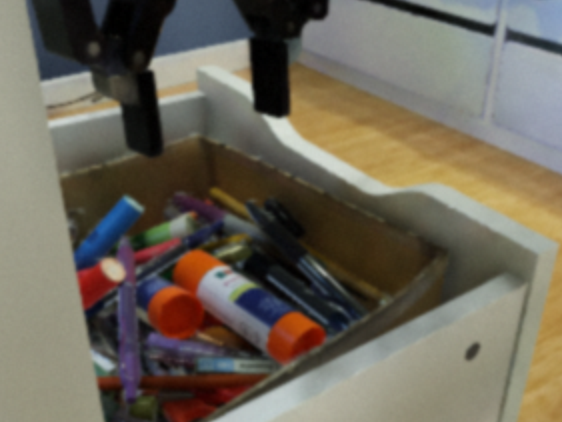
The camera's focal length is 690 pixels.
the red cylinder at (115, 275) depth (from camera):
378 millimeters
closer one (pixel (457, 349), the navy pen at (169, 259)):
pixel (457, 349)
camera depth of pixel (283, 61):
332 millimeters
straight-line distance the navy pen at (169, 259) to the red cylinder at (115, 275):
47 millimeters
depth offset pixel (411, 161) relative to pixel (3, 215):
1383 millimeters
